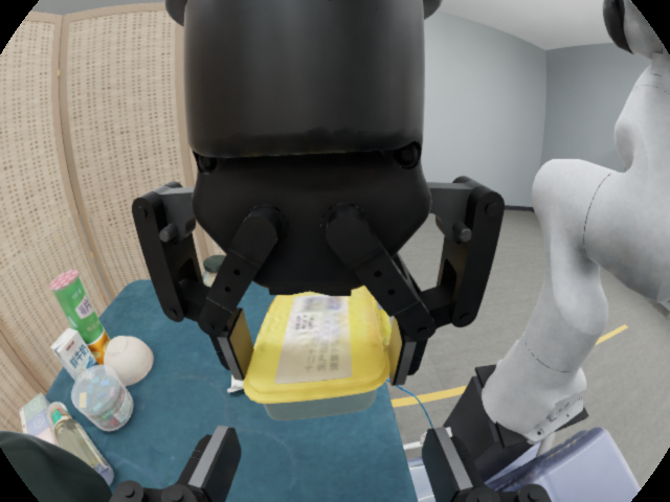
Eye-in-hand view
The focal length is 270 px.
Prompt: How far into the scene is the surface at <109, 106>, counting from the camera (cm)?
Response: Its depth is about 54.7 centimetres.

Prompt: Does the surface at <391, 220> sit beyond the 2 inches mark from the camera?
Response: yes

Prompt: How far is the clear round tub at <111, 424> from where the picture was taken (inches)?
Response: 10.1 inches.

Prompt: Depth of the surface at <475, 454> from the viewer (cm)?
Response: Looks like 32.3 centimetres.

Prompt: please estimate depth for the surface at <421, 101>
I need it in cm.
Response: It's roughly 6.0 centimetres from the lens.

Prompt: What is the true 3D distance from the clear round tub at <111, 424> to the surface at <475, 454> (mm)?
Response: Best guess: 611 millimetres.

